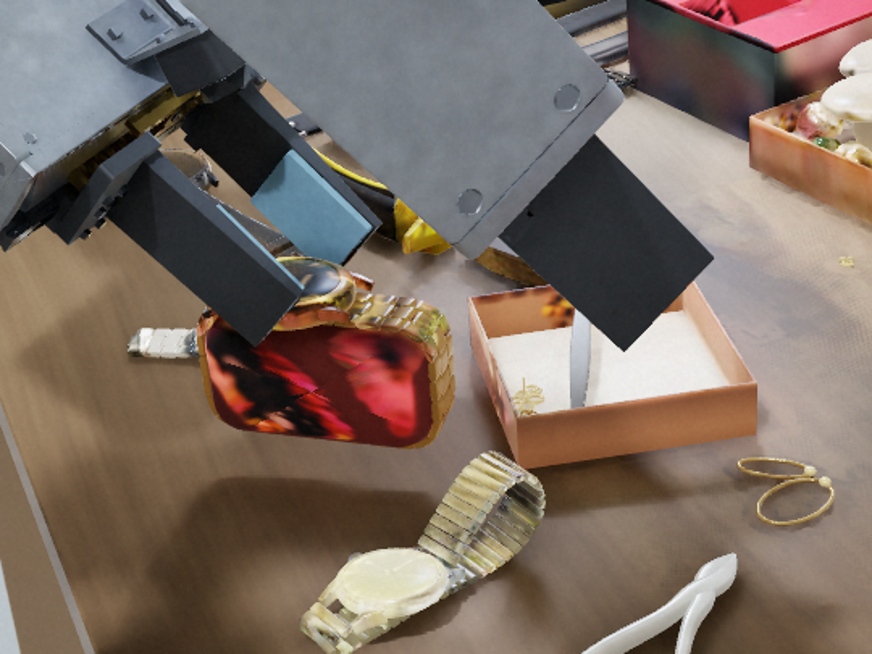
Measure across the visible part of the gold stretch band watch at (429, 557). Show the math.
True span ~ 9.0 cm
Endpoints: (318, 644), (534, 476)
Span in pixels = sqrt((534 - 318)**2 + (644 - 476)**2) = 274 px
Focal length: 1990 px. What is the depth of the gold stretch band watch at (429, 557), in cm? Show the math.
Depth = focal length * true span / span in pixels = 1990 * 9.0 / 274 = 65.4 cm
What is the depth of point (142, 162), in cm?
63.1
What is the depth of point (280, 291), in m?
0.634
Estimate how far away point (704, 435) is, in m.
0.692
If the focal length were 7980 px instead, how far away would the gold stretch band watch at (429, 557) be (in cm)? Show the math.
Depth = focal length * true span / span in pixels = 7980 * 9.0 / 274 = 262.1 cm
